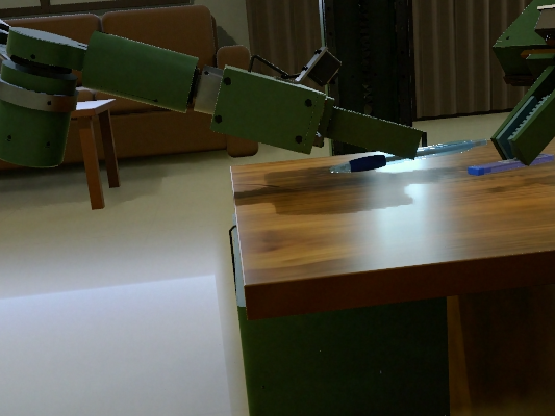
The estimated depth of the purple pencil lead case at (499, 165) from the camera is 17.8 inches.
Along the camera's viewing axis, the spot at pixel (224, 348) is 50.6 inches out.
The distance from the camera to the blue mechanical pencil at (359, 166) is 20.8 inches.
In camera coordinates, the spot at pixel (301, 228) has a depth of 15.7 inches.
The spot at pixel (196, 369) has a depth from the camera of 47.7 inches.
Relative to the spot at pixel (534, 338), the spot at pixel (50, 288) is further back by 49.2 inches.
